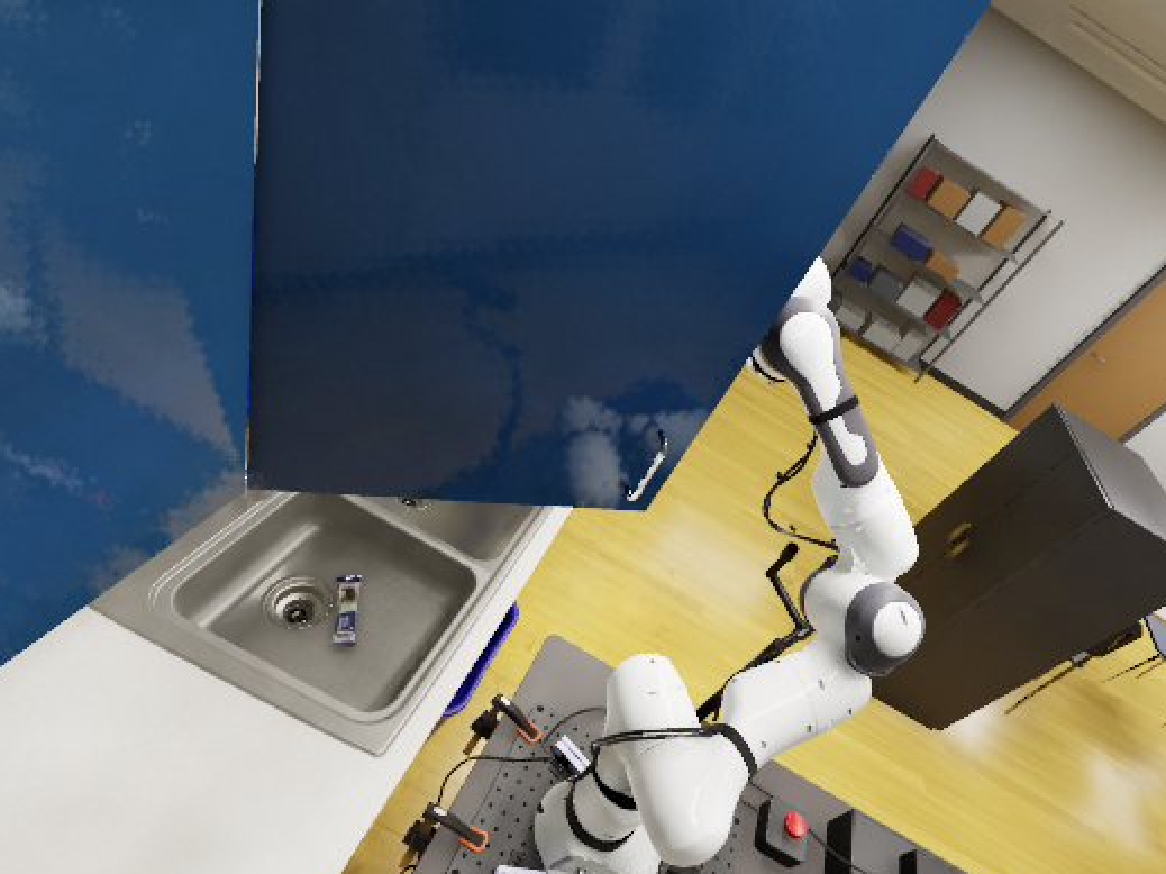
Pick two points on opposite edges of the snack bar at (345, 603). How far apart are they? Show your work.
Actual span: about 14.9 cm
Edge pixels: (342, 644), (348, 575)
Span in the image = sqrt((348 - 342)^2 + (644 - 575)^2) = 69 px
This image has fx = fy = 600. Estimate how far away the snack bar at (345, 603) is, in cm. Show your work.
Distance = focal length * actual span / span in the image = 600 * 14.9 / 69 = 129.6 cm
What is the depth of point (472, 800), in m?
0.981
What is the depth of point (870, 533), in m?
0.821
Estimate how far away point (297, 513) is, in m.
1.280
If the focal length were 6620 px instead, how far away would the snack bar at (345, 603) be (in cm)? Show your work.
Distance = focal length * actual span / span in the image = 6620 * 14.9 / 69 = 1429.5 cm
